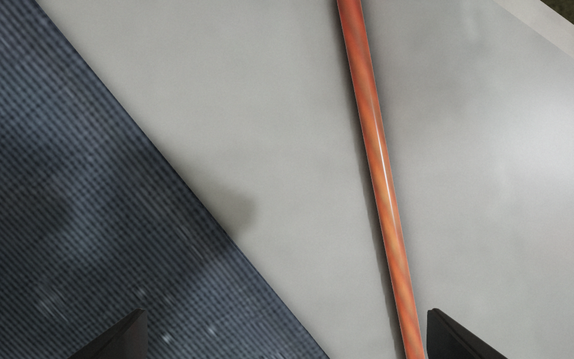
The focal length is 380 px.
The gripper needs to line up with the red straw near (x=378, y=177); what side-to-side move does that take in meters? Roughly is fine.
0.04 m right.

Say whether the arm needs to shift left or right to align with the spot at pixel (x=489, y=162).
Right.

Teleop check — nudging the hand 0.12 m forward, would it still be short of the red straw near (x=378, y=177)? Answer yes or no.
No.

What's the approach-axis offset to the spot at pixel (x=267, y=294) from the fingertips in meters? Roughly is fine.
0.07 m.

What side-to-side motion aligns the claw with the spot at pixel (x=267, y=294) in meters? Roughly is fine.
0.01 m left.

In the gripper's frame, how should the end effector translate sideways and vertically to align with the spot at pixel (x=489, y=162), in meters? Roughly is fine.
0.08 m right; 0.04 m up.

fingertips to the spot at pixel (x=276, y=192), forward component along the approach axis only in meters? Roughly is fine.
0.06 m.

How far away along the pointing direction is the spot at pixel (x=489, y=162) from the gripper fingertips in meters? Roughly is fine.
0.06 m.

